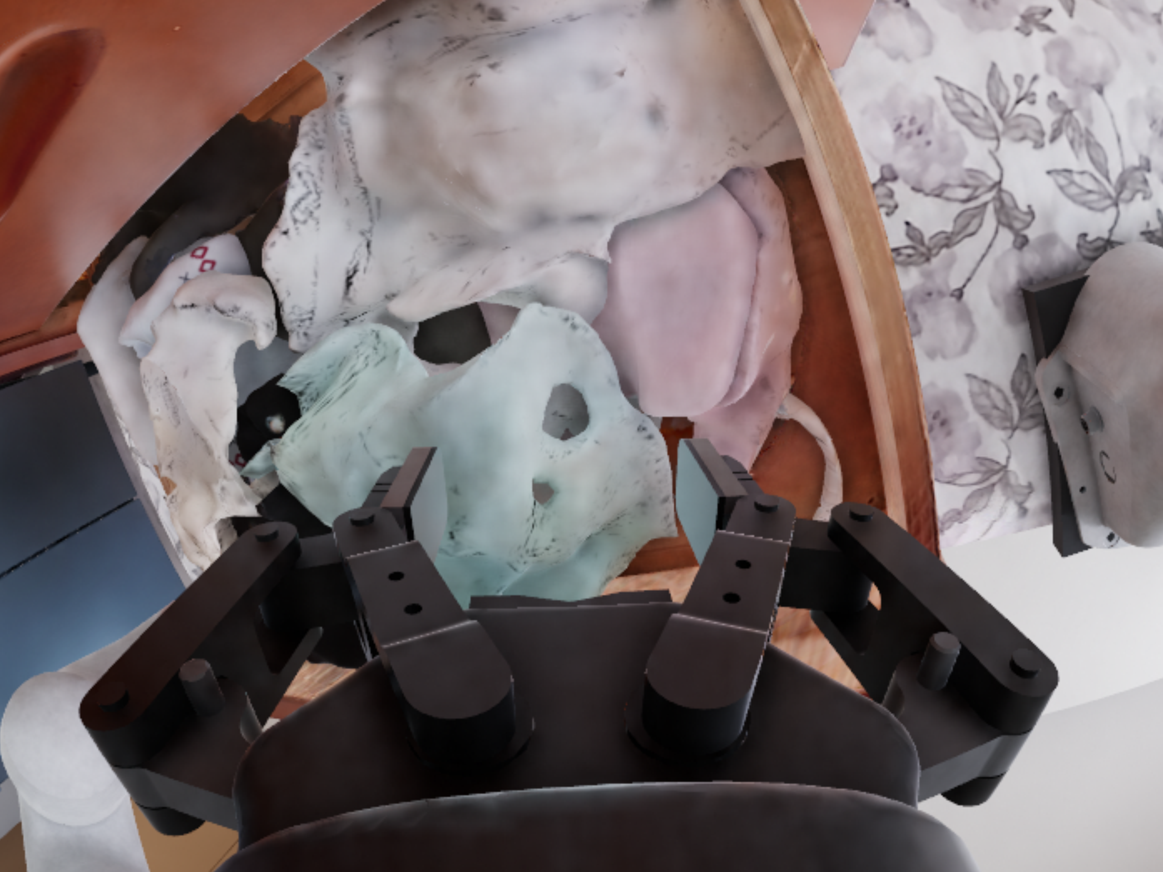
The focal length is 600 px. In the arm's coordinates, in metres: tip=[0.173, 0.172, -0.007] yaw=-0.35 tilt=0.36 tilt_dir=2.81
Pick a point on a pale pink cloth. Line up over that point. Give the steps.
Pale pink cloth: at (770, 382)
Going straight down, the gripper lands at: (630, 390)
Offset right in the picture ≈ 0.053 m
Offset up in the picture ≈ 0.004 m
Picture right, in the arm's axes = (cos(yaw), sin(yaw)) = (cos(-0.35), sin(-0.35)) = (0.939, -0.343)
Picture up, in the arm's axes = (-sin(yaw), cos(yaw)) = (0.343, 0.939)
Move = offset right * picture right + offset up * picture up = 0.053 * (0.939, -0.343) + 0.004 * (0.343, 0.939) = (0.051, -0.014) m
Goal = tip + move = (0.173, 0.172) + (0.051, -0.014) = (0.224, 0.158) m
Distance to move = sqrt(0.051^2 + (-0.014)^2) = 0.053 m
Lined up before the move (within 0.02 m)? 0.053 >= 0.02, so no
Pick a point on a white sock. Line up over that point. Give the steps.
White sock: at (234, 255)
Going straight down, the gripper lands at: (630, 390)
Offset right in the picture ≈ -0.174 m
Offset up in the picture ≈ 0.063 m
Picture right, in the arm's axes = (cos(yaw), sin(yaw)) = (cos(-0.35), sin(-0.35)) = (0.939, -0.343)
Picture up, in the arm's axes = (-sin(yaw), cos(yaw)) = (0.343, 0.939)
Move = offset right * picture right + offset up * picture up = -0.174 * (0.939, -0.343) + 0.063 * (0.343, 0.939) = (-0.142, 0.119) m
Goal = tip + move = (0.173, 0.172) + (-0.142, 0.119) = (0.031, 0.291) m
Distance to move = sqrt((-0.142)^2 + 0.119^2) = 0.185 m
Lined up before the move (within 0.02 m)? 0.185 >= 0.02, so no
